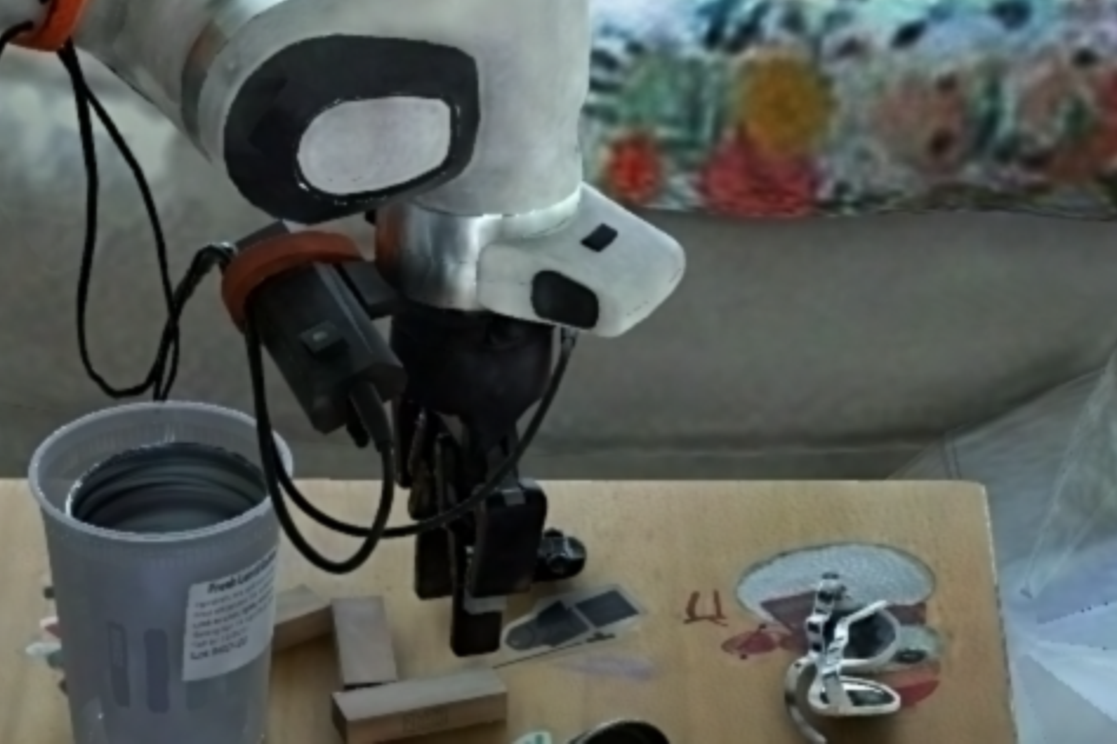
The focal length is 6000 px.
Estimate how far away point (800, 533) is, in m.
2.86
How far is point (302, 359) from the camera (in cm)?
253.8
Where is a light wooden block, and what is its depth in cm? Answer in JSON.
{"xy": [387, 707], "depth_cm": 268.9}
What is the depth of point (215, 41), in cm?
250.1
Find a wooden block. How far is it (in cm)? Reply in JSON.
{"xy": [359, 660], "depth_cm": 272.4}
